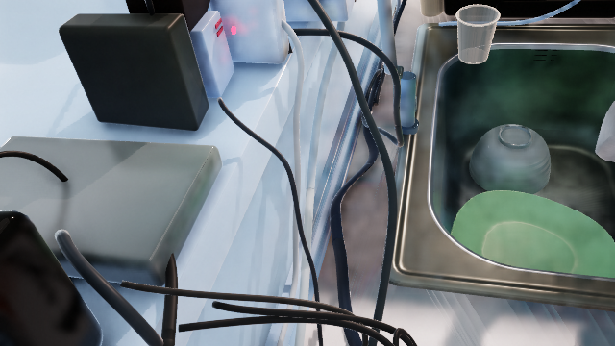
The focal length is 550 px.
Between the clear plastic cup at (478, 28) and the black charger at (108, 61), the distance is sixty-two centimetres.
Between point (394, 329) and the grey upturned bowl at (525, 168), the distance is sixty-five centimetres.
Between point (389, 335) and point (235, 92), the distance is twenty-nine centimetres.
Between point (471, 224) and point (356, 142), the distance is twenty-three centimetres.
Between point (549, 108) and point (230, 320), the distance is eighty-six centimetres.
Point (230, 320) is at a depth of twenty-nine centimetres.
